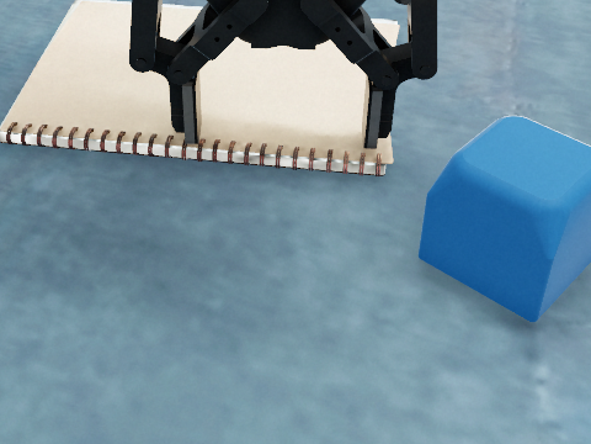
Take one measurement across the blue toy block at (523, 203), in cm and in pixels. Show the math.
Real span ≈ 7.8 cm
Edges: (475, 289), (563, 134)
Span in the image = sqrt((563 - 475)^2 + (289 - 134)^2) = 178 px
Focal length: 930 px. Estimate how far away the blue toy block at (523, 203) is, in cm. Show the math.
Distance from the camera = focal length * real span / span in the image = 930 * 7.8 / 178 = 40.8 cm
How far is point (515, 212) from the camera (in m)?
0.38
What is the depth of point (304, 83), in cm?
53.2
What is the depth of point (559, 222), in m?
0.37
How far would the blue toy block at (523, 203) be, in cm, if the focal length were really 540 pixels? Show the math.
Distance from the camera = focal length * real span / span in the image = 540 * 7.8 / 178 = 23.7 cm
